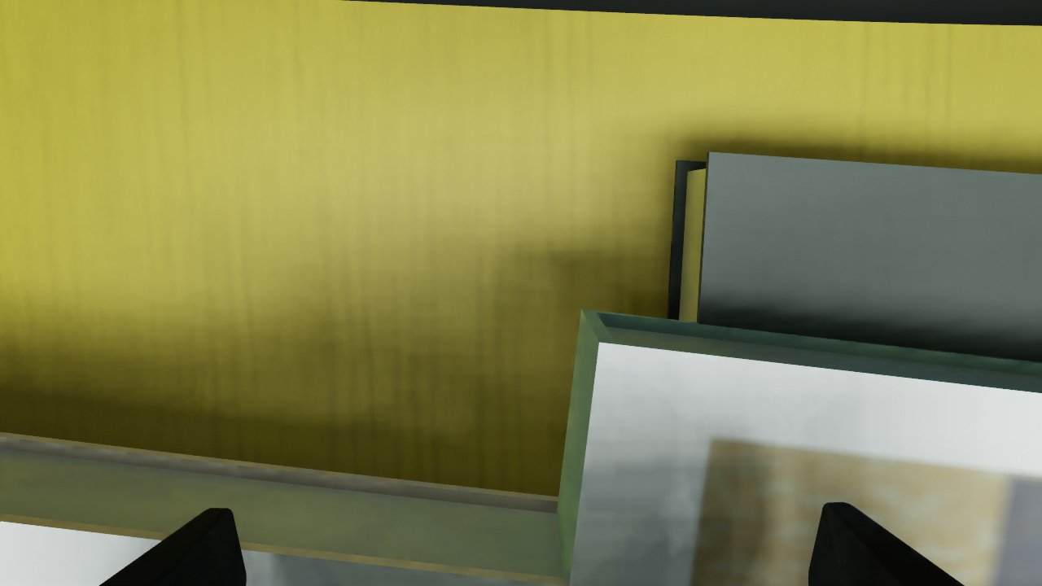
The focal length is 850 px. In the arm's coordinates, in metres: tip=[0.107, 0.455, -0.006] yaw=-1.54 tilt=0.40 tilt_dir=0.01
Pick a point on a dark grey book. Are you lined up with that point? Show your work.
Dark grey book: pixel (982, 244)
Going straight down, the gripper lands at: (525, 394)
Gap right in the picture ≈ 0.082 m
Gap up in the picture ≈ 0.036 m
Picture right, in the arm's axes = (cos(yaw), sin(yaw)) = (cos(-1.54), sin(-1.54)) = (0.031, -1.000)
Picture up, in the arm's axes = (-sin(yaw), cos(yaw)) = (1.000, 0.031)
Move = gap right · picture right + gap up · picture up = 0.082 · (0.031, -1.000) + 0.036 · (1.000, 0.031) = (0.039, -0.081) m
New position = tip + move = (0.107, 0.455) + (0.039, -0.081) = (0.146, 0.374) m
Distance to move = √(0.039² + (-0.081)²) = 0.090 m
Lined up (within 0.02 m)? 0.090 ≥ 0.02, so no
